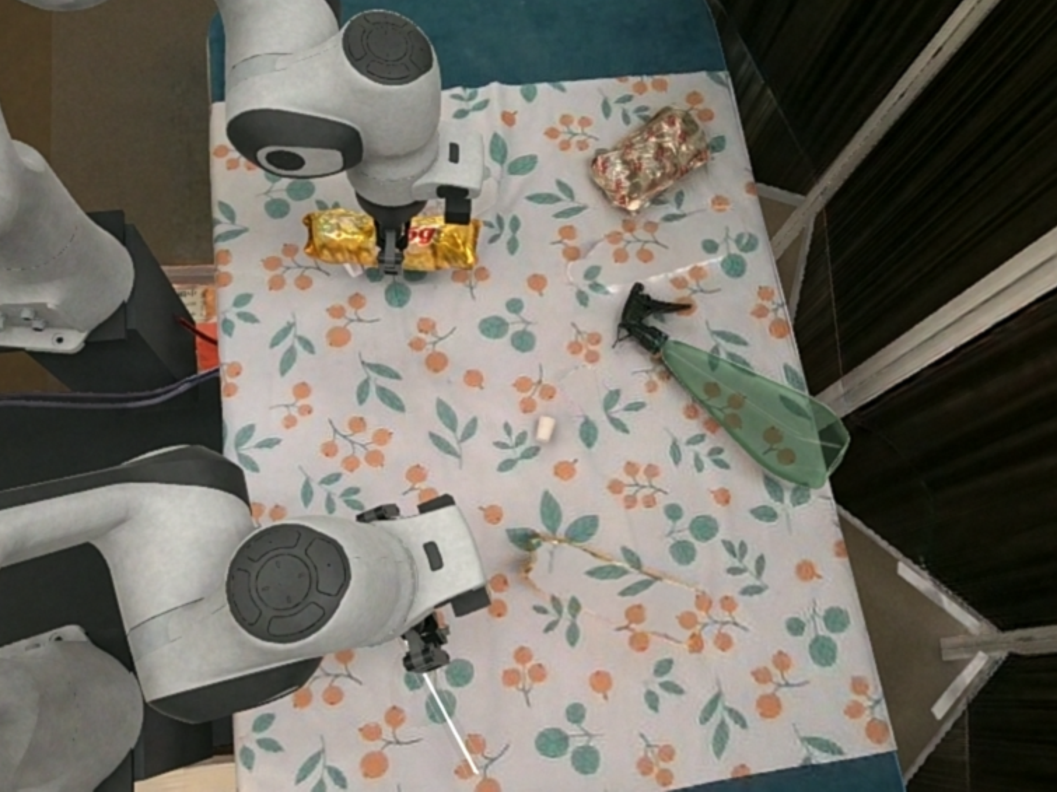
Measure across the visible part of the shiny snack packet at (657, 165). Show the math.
True size ≈ 8.6 cm
Edge pixels: (633, 132), (671, 184)
Apparent size = √((671 − 633)² + (184 − 132)²) = 64 px
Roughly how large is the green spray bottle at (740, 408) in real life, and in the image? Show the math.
True size ≈ 20.3 cm
Edge pixels: (679, 378), (841, 459)
Apparent size = √((841 − 679)² + (459 − 378)²) = 181 px
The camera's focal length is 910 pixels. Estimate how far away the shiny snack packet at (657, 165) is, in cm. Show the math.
Depth = focal length × true size / apparent size = 910 × 8.6 / 64 = 122.3 cm
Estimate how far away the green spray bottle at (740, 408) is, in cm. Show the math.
Depth = focal length × true size / apparent size = 910 × 20.3 / 181 = 102.1 cm
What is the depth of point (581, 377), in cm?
110.0
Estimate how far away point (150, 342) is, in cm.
113.5
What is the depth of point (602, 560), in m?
1.033
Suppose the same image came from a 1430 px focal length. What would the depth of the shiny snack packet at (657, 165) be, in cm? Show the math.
Depth = focal length × true size / apparent size = 1430 × 8.6 / 64 = 192.2 cm
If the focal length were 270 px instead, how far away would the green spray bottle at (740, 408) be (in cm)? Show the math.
Depth = focal length × true size / apparent size = 270 × 20.3 / 181 = 30.3 cm
